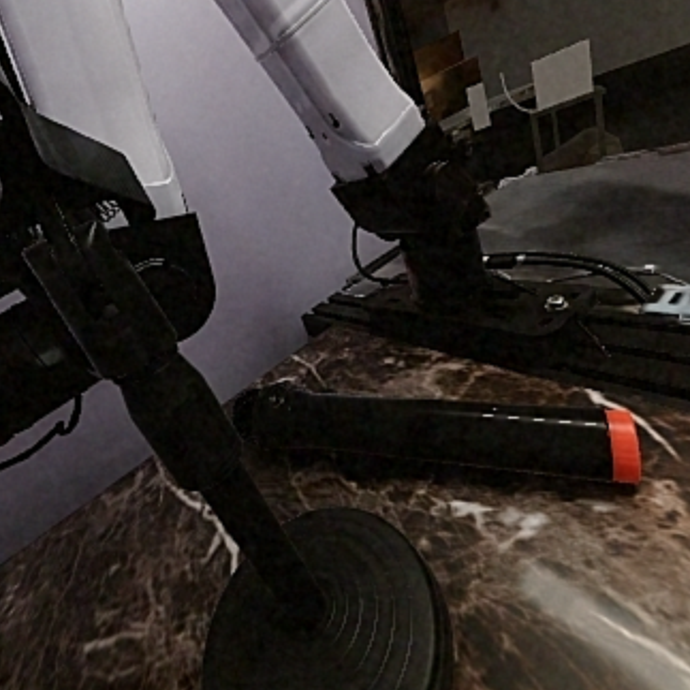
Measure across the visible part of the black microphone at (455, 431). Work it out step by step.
Real size ≈ 23.0 cm
Edges: (233, 412), (638, 448)
Size in pixels = √((638 - 233)² + (448 - 412)²) = 407 px
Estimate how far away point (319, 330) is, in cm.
49.3
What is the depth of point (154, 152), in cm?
19.1
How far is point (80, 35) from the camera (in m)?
0.171
